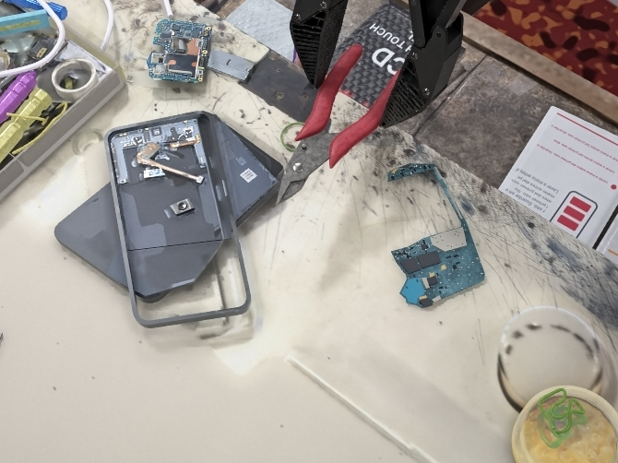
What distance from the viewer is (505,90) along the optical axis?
2.605 feet

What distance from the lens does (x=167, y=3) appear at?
73.1 centimetres

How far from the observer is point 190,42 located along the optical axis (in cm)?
70.9

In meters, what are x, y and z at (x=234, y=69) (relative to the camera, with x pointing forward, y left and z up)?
(0.701, 0.061, 0.133)

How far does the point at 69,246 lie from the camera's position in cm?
62.3

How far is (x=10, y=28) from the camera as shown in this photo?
0.676 m

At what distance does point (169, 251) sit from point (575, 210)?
1.126 feet

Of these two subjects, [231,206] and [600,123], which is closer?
[231,206]

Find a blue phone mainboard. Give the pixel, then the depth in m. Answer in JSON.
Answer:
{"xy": [187, 65], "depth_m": 0.692}

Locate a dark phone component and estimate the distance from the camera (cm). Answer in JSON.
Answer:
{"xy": [171, 264], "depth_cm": 61.1}

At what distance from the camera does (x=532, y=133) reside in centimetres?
77.2

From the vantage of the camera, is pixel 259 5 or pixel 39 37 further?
pixel 259 5

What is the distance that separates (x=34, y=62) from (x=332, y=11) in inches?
10.71

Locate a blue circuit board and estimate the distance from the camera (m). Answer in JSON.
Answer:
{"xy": [443, 274], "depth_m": 0.612}

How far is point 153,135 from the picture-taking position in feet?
2.162

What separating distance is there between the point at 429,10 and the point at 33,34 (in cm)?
35.2

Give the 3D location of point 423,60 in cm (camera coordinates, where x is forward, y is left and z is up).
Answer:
(53.8, -7.2, 10.7)

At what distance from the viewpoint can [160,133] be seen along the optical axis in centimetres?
65.9

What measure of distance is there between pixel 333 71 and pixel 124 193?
17.9 centimetres

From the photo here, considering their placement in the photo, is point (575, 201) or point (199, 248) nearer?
point (199, 248)
